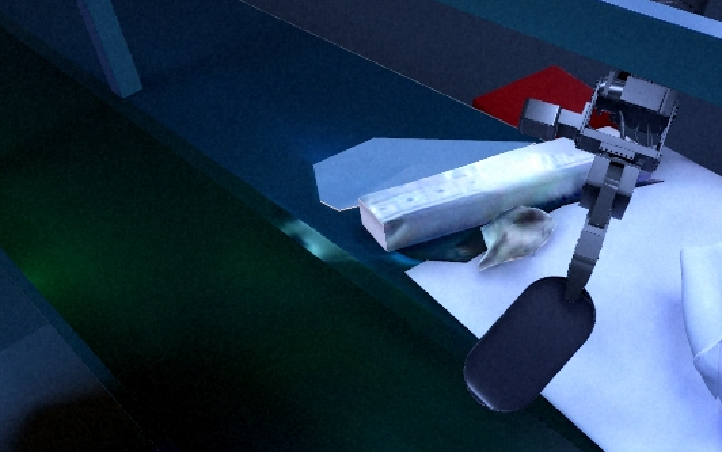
Q1. How far is the point at (415, 208) away from the point at (646, 242) (feet)? Tell me briefly.
A1. My estimate is 1.1 ft.

Q2. Which lies at the greater depth: the point at (572, 346) or the point at (624, 284)? Tell me briefly.
A2. I'd go with the point at (624, 284).

Q3. Who is nearer to the camera, the point at (543, 318) or the point at (646, 242)? Tell me briefly.
A3. The point at (543, 318) is closer to the camera.

Q4. Depth reading at the point at (645, 440) (feet)? Tell me briefly.
A4. Somewhere near 3.9 ft.

Q5. Estimate how far the point at (624, 284) lies from the point at (543, 318) in the physical scene. Measure in feet. Tell me briefly.
A5. Just about 0.8 ft.

Q6. Please give distance of the point at (581, 147) from the point at (645, 440). Measure in feet. Tell me briefly.
A6. About 1.2 ft, straight-line.

Q7. Which is the closer of the two, the point at (415, 208) or the point at (581, 147)? Tell me briefly.
A7. It looks like the point at (581, 147) is nearer.

